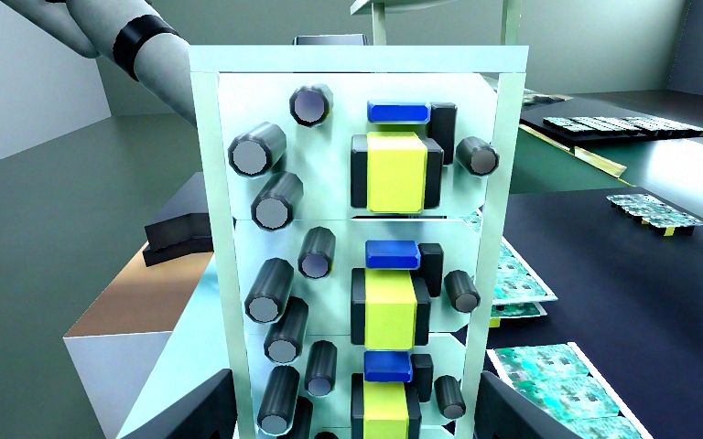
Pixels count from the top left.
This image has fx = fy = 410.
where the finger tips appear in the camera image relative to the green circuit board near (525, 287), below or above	Below
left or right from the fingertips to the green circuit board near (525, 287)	Right
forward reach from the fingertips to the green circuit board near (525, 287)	8.0 inches
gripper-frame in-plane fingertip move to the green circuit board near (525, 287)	5.3 inches to the right, 3.3 inches down
